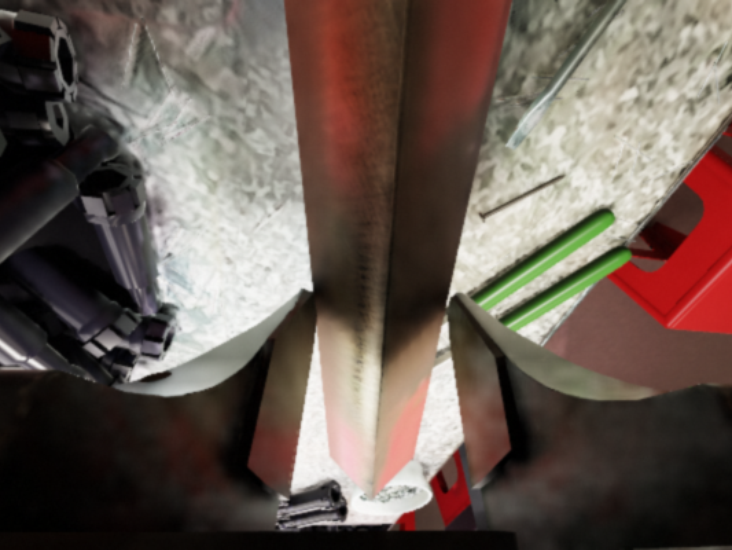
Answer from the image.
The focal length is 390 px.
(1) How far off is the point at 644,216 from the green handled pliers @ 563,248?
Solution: 47 millimeters
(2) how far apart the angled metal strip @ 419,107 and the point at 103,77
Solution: 125 millimeters
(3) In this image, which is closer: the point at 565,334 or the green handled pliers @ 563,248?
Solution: the green handled pliers @ 563,248
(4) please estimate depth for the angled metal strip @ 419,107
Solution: 83 millimeters
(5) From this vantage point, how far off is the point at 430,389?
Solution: 289 millimeters
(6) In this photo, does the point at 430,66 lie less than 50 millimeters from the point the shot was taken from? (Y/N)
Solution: N
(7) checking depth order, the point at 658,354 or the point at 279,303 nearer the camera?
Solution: the point at 279,303
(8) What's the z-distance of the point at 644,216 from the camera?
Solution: 195 millimeters
